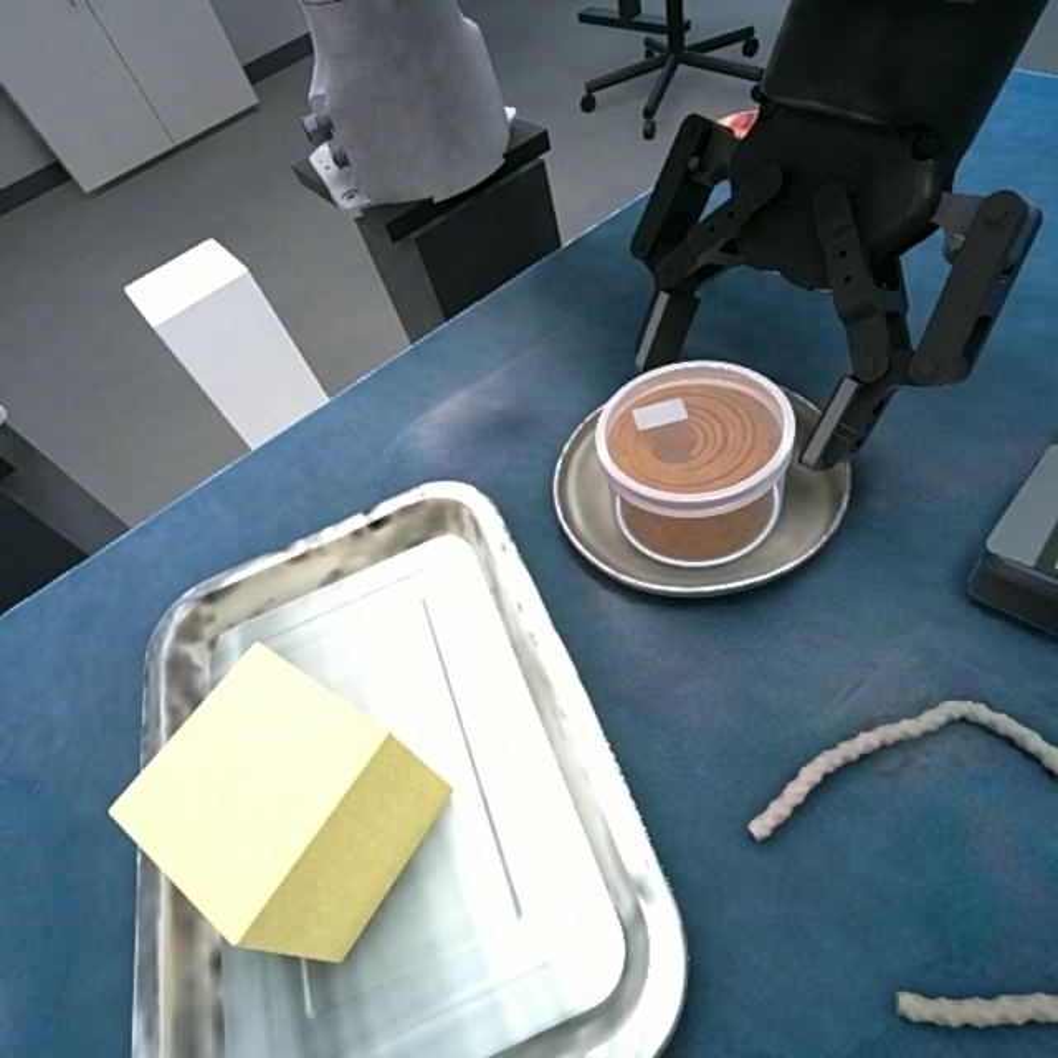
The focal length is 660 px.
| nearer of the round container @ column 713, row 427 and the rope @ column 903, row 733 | rope |
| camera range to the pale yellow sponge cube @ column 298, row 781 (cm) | 20.7 |
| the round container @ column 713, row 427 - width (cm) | 7.4 |
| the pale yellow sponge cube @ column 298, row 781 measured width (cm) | 9.4 |
